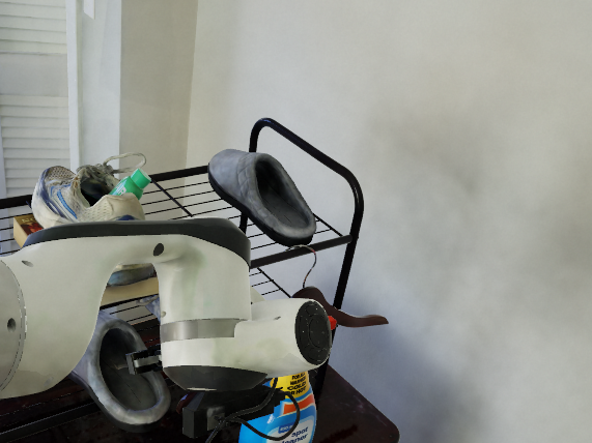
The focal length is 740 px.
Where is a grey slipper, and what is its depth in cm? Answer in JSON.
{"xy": [278, 212], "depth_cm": 113.8}
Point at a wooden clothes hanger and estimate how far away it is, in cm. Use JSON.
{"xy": [365, 320], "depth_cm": 126.9}
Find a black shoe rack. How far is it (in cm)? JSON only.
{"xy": [344, 271], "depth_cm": 118.6}
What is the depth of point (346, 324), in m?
1.241
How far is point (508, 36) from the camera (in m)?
1.192
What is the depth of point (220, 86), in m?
1.907
